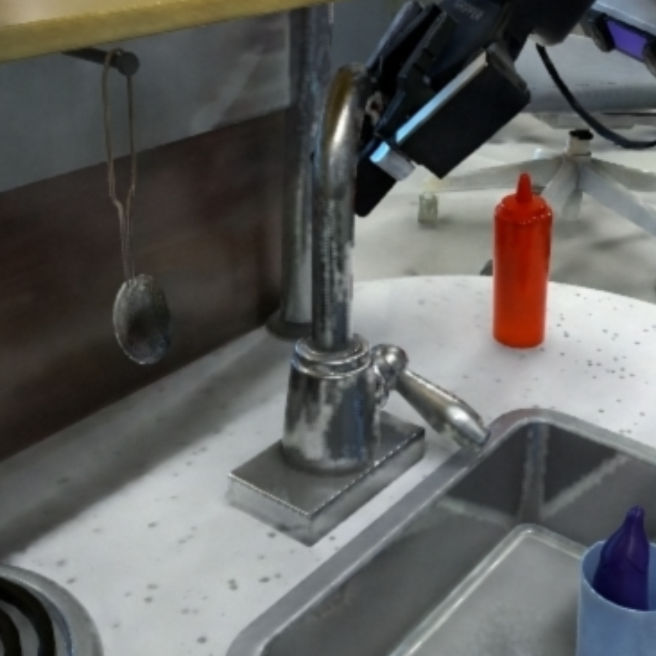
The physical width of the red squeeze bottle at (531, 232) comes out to 3.4 centimetres.
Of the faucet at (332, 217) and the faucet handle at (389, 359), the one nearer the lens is the faucet.
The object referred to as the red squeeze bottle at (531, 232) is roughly 11.0 centimetres long.
